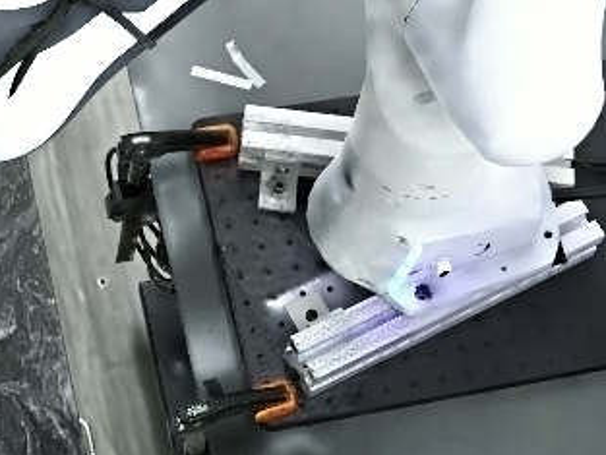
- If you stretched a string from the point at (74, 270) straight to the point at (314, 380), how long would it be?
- Roughly 0.96m
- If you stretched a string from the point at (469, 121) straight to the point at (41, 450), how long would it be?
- Roughly 0.42m
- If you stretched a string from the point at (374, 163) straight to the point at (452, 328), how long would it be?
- Roughly 0.23m
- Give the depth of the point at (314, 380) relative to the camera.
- Roughly 1.41m
